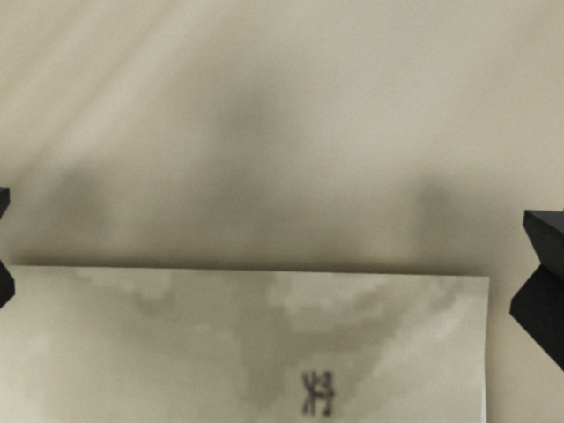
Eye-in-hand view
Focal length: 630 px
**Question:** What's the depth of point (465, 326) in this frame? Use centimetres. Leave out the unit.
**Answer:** 17.1

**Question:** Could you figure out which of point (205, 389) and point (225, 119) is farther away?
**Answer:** point (225, 119)

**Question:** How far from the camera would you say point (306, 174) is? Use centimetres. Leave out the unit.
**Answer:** 19.3

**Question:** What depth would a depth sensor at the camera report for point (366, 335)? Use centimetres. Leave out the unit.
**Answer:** 17.1

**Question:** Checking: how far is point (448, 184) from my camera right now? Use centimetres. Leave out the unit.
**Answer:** 19.4

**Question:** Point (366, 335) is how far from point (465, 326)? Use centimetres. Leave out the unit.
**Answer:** 2.7

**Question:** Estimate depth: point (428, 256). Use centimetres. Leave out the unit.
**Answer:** 19.1

